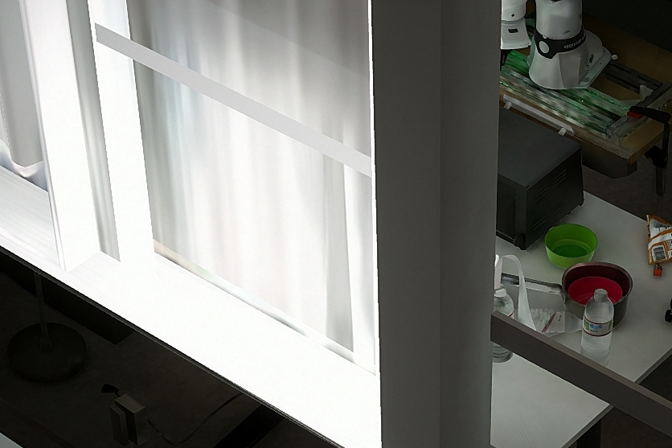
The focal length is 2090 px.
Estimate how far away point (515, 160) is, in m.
4.66
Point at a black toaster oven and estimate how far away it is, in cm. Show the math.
Pixel: (528, 203)
Opposite edges: (539, 238), (542, 111)
Size in pixels = sqrt((542 - 539)^2 + (238 - 111)^2) = 127 px
Actual size: about 29.4 cm
Depth = focal length * actual size / size in pixels = 2090 * 29.4 / 127 = 483.8 cm
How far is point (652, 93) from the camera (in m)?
5.19
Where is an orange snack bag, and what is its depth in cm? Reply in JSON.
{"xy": [665, 248], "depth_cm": 469.9}
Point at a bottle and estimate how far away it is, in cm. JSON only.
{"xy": [594, 308], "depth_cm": 433.5}
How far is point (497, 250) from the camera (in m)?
4.74
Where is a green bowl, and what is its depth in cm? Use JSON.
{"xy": [557, 240], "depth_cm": 475.2}
